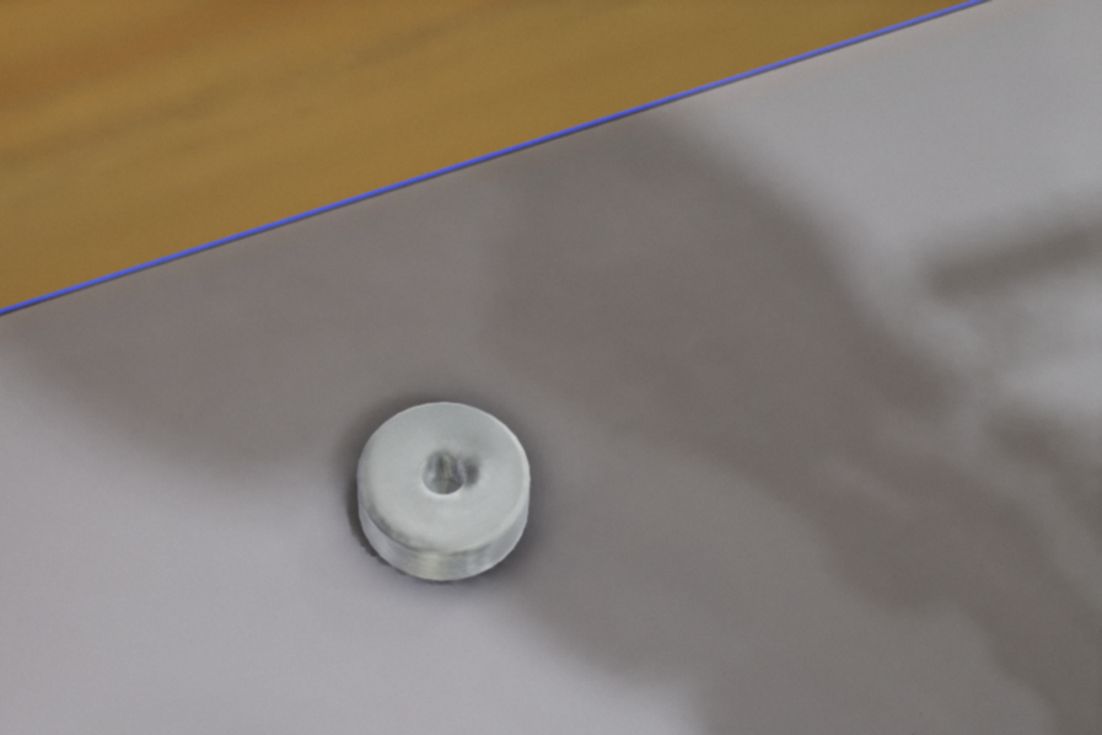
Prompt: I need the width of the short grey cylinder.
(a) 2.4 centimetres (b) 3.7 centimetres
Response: a

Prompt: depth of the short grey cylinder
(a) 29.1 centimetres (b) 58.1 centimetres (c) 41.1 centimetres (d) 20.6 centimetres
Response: c

